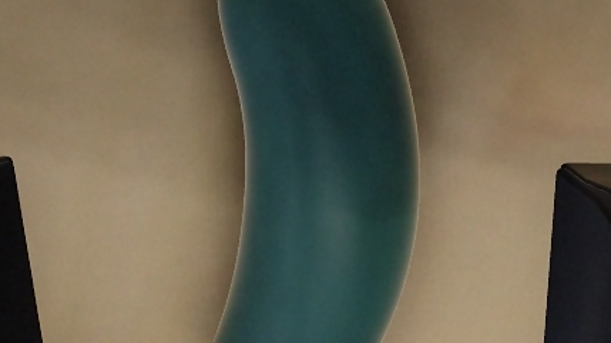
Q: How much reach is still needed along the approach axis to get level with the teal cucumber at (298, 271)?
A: 2.1 cm.
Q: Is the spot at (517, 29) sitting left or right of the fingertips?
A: Right.
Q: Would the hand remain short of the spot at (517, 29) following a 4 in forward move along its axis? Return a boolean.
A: False
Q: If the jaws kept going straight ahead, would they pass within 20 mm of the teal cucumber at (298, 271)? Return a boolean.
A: True
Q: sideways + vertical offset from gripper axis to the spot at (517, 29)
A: Right 2.7 cm / up 1.4 cm.
